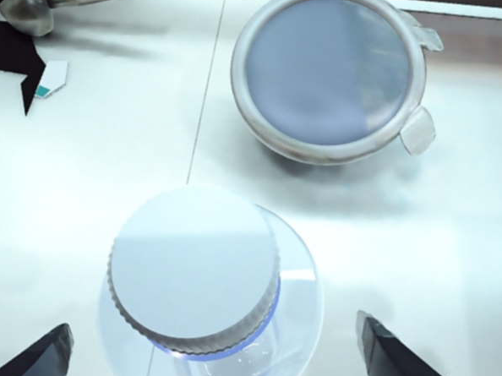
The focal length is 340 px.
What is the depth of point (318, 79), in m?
0.286
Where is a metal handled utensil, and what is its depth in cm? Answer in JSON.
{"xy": [30, 12], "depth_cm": 36.9}
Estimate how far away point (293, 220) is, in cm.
31.9
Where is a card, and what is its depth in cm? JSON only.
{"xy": [51, 77], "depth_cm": 37.6}
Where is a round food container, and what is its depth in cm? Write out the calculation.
Location: (336, 46)
Endpoints: (230, 65), (425, 82)
Apparent size = √((425 - 230)² + (82 - 65)²) = 196 px
Physical size ≈ 16.1 cm
Depth = focal length × physical size / apparent size = 340 × 16.1 / 196 = 27.9 cm
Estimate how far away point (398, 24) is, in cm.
28.5
